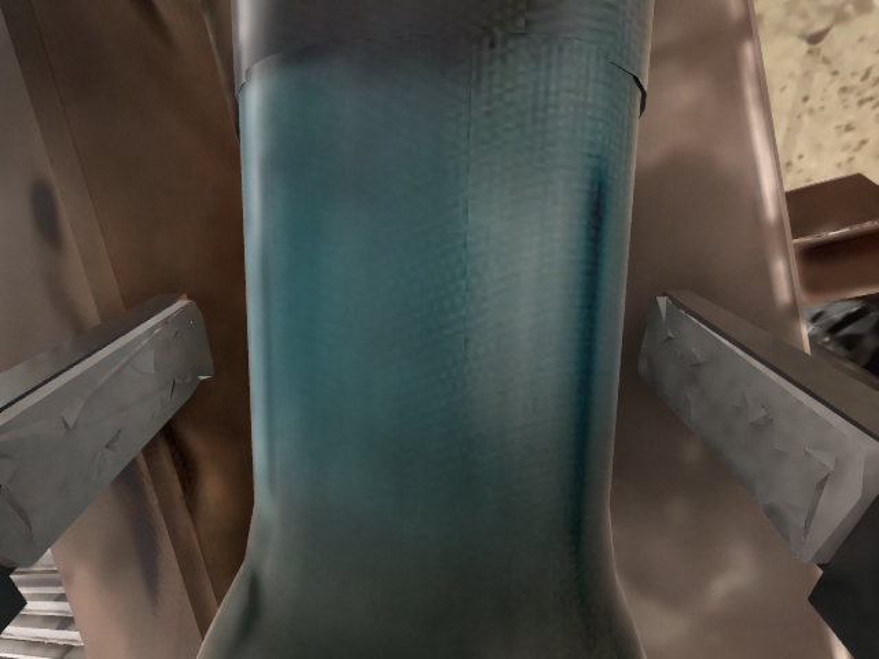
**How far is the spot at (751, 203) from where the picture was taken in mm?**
78 mm

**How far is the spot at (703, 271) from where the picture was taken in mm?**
83 mm

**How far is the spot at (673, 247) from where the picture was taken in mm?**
84 mm

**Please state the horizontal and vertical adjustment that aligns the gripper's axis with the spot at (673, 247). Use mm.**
right 50 mm and up 12 mm

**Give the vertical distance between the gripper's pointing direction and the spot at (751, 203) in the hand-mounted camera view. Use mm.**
up 21 mm

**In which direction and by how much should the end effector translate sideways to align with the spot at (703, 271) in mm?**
right 56 mm

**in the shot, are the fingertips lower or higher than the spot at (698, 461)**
higher

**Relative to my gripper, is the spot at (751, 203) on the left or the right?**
right

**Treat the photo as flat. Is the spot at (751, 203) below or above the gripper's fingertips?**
above

